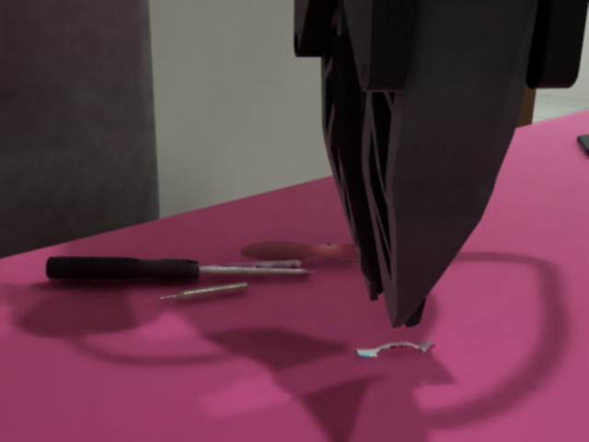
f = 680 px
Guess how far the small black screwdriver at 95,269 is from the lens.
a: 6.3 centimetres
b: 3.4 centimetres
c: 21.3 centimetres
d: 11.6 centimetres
c
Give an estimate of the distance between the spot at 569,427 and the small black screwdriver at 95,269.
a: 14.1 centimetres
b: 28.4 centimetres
a
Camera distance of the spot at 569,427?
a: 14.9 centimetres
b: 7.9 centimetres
a
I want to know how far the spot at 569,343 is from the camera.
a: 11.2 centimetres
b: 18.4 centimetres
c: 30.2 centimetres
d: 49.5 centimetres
b
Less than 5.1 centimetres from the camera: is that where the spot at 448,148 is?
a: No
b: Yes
a
